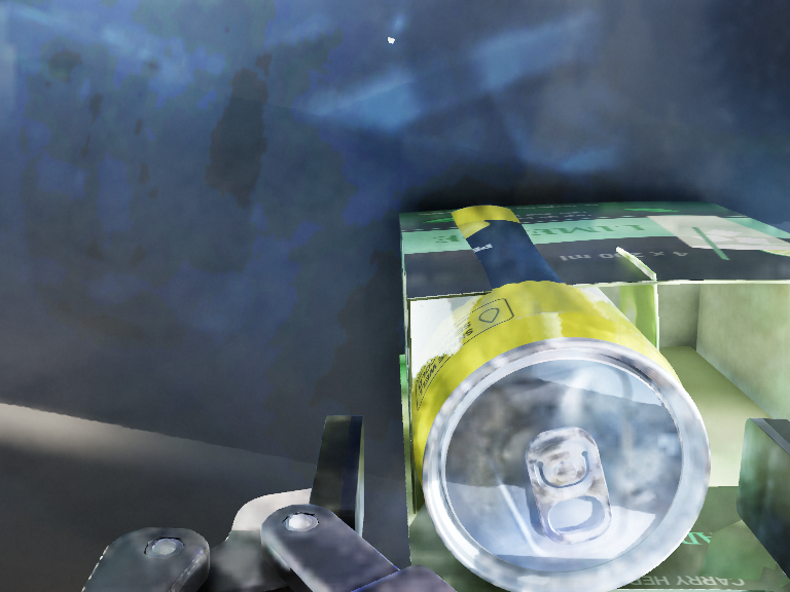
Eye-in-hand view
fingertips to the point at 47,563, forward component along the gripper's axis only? Around 12.8 centimetres
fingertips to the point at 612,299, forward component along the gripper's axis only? Around 12.4 centimetres
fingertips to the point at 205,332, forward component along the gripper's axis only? Around 12.7 centimetres
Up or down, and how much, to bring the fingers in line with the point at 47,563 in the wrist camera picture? Down 11.9 centimetres
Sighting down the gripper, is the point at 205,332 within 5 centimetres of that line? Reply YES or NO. NO
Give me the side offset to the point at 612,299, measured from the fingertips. Right 5.0 centimetres
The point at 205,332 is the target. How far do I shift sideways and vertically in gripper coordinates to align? Left 10.1 centimetres, then down 1.9 centimetres
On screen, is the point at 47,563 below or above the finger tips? Below
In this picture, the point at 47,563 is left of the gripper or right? Left
